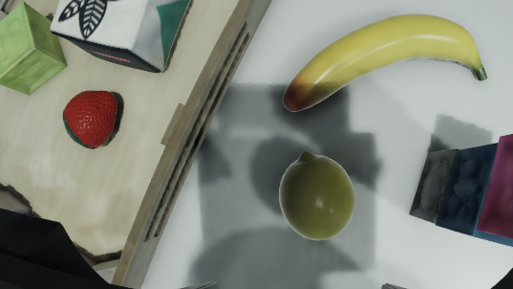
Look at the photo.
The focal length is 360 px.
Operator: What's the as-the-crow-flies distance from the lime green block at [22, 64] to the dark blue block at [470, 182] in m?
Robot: 0.348
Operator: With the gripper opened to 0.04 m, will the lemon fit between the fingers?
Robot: no
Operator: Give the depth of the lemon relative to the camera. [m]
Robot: 0.221
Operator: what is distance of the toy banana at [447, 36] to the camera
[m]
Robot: 0.269
